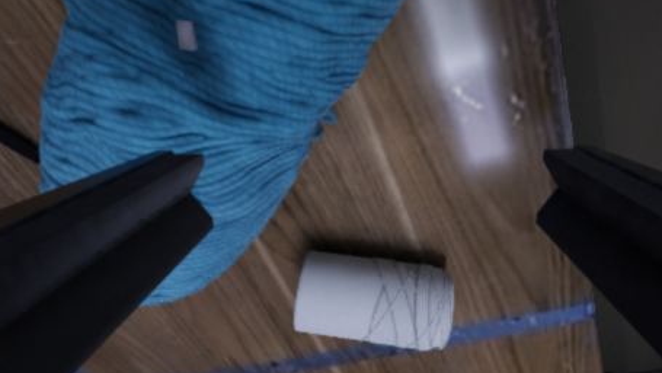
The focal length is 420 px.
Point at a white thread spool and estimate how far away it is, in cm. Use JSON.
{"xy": [367, 295], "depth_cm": 26.1}
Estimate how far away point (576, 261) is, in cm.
8.6
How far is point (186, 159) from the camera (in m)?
0.10
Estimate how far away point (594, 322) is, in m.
0.33
